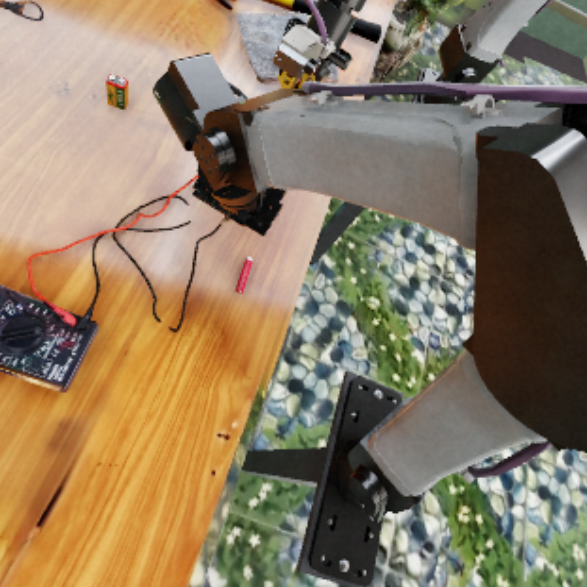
real distance the spot at pixel [572, 204] to the spot at pixel [178, 401]:
44.6 centimetres
farther from lens, the spot at pixel [104, 2] or the spot at pixel [576, 293]:
The spot at pixel [104, 2]
nearer the camera, the spot at pixel [335, 170] or the spot at pixel [572, 204]:
The spot at pixel [572, 204]
the spot at pixel [178, 401] distance from viewpoint:
49.5 centimetres
camera depth of the spot at pixel [355, 148]:
21.7 centimetres
the spot at pixel [335, 170] distance from the spot at pixel [576, 293]:
14.1 centimetres
